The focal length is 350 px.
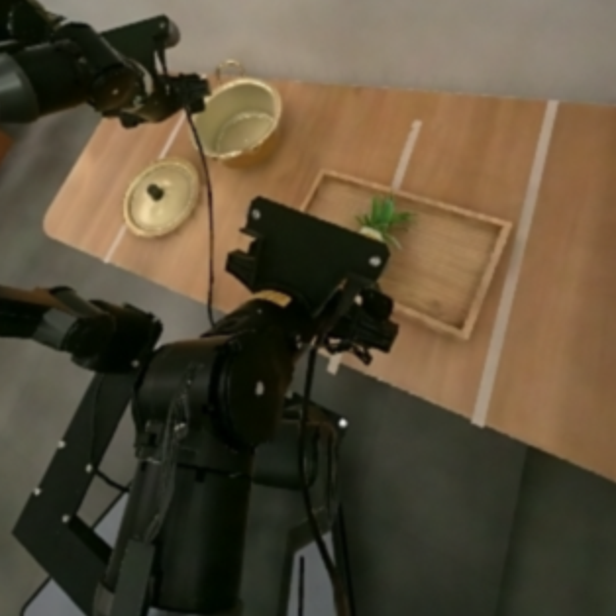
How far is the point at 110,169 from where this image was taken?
0.630m

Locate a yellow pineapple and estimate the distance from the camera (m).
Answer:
(375, 228), 0.462 m

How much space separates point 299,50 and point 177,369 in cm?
57.7

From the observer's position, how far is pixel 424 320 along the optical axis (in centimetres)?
46.1

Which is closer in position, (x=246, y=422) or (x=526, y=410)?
(x=246, y=422)

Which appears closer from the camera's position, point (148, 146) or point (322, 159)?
point (322, 159)

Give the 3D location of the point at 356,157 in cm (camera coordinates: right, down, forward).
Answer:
(7.2, -24.9, 54.4)

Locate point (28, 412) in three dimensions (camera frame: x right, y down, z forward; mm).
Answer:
(-1178, 422, 1379)

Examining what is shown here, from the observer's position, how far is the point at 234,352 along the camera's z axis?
0.178 metres

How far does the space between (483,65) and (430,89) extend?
8.3 centimetres

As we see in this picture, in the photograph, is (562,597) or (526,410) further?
(562,597)

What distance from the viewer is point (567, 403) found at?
45.2 centimetres

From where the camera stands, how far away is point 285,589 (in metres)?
0.278

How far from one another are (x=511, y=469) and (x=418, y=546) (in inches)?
12.33

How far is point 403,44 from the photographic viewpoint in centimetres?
46.5

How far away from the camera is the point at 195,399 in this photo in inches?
6.53

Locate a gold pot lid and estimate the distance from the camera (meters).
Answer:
[177,185], 0.580 meters

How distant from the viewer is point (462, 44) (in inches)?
17.57

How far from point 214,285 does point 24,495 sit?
1421 millimetres
